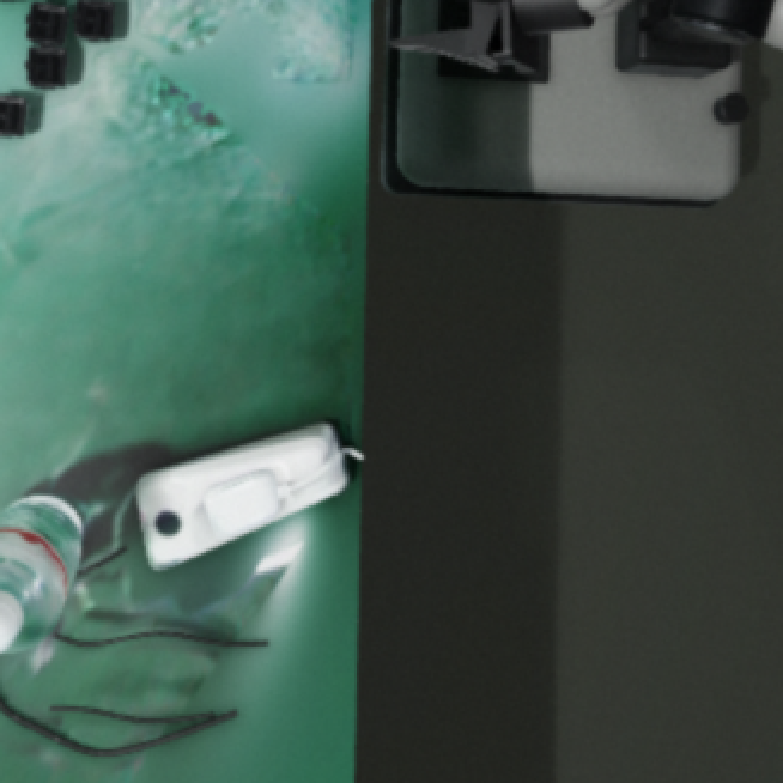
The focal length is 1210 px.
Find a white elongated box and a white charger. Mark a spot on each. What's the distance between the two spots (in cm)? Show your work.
White elongated box: at (178, 513), depth ≈ 92.0 cm
White charger: at (235, 496), depth ≈ 91.4 cm
Gap in the image plane ≈ 4.7 cm
Depth gap = 92.0 - 91.4 = 0.6 cm
Distance = sqrt(gap in the image plane^2 + depth gap^2) = sqrt(4.7^2 + 0.6^2) = 4.7 cm
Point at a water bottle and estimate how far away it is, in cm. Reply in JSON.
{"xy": [37, 549], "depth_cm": 79.2}
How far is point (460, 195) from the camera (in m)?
1.659
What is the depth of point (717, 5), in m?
0.769
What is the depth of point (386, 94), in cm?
165.2
